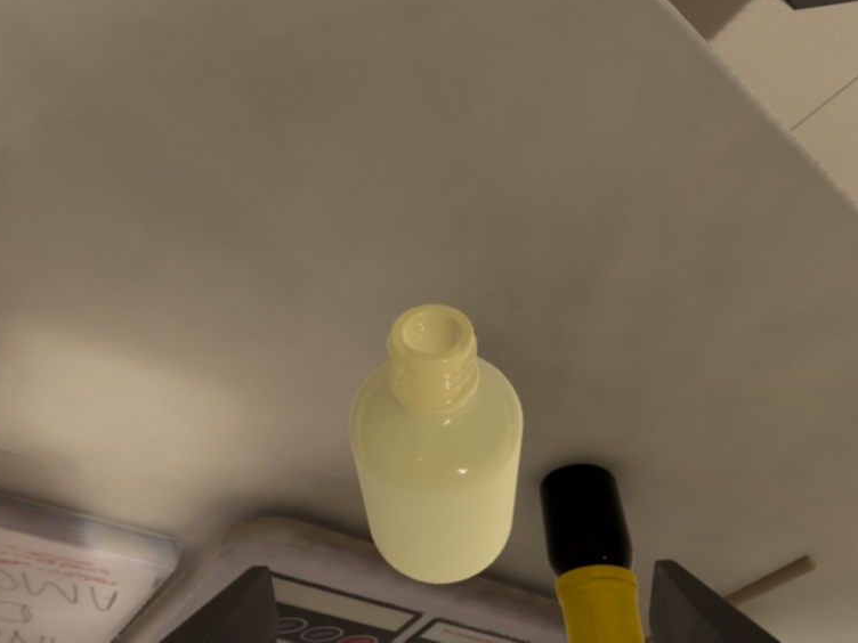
Input: How far is the black bottle at (583,547) from the end effector fingertips?
[A] 77 mm
[B] 11 mm
[C] 21 mm
[D] 40 mm
Output: [A]
Input: Which is the closer one to the gripper tips, the pale yellow dropper bottle at (438,511) or the long thin brown rod?
[A] the pale yellow dropper bottle
[B] the long thin brown rod
Output: [A]
Input: Say the depth of pixel (637,440).
[A] 264 mm
[B] 123 mm
[C] 180 mm
[D] 84 mm
Output: [C]
Input: nearest to the jaws — pixel (832,418) or pixel (264,156)?
[A] pixel (264,156)
[B] pixel (832,418)
Output: [A]
